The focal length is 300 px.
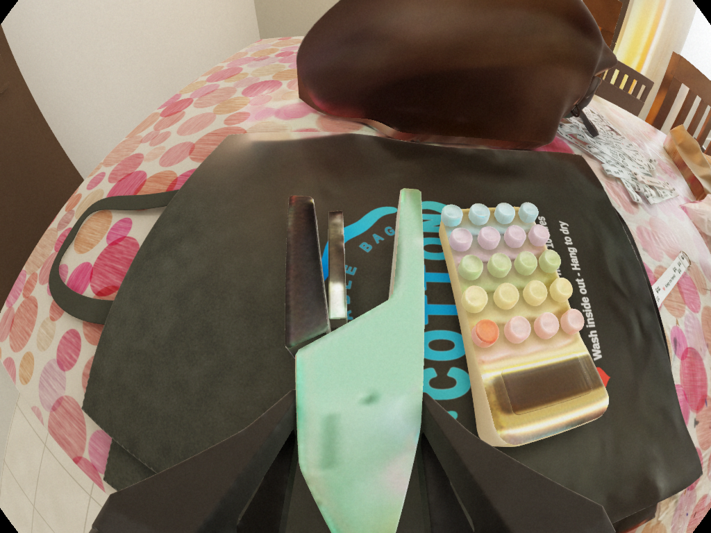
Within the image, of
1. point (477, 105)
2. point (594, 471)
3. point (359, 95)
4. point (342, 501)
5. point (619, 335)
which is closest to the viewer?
point (342, 501)

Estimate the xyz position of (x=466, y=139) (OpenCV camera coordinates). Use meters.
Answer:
(0.117, -0.133, 0.278)

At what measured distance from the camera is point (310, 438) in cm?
8.2

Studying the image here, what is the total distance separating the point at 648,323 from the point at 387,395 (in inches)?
8.57

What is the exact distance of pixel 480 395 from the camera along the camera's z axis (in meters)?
0.124

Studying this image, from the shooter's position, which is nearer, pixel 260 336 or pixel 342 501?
pixel 342 501

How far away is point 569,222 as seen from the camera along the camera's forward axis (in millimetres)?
191

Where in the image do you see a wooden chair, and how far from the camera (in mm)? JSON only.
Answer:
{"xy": [655, 116], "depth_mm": 434}

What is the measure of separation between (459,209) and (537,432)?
13.2 centimetres

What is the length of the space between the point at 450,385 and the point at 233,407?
0.116 meters

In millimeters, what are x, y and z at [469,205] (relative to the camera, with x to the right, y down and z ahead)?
(84, -45, 204)

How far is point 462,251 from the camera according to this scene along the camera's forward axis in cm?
16.7

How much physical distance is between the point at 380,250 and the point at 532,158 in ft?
0.569

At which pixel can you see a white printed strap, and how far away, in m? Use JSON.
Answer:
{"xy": [669, 283], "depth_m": 0.186}

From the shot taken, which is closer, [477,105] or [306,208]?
[306,208]

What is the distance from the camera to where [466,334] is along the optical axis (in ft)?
0.480

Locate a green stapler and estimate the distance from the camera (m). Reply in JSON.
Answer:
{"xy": [366, 407], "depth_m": 0.088}

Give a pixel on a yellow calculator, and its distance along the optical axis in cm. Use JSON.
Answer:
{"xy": [514, 372], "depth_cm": 12.2}

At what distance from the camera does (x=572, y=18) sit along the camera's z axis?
142 millimetres

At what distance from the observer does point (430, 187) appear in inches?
8.50

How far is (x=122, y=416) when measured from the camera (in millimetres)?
128
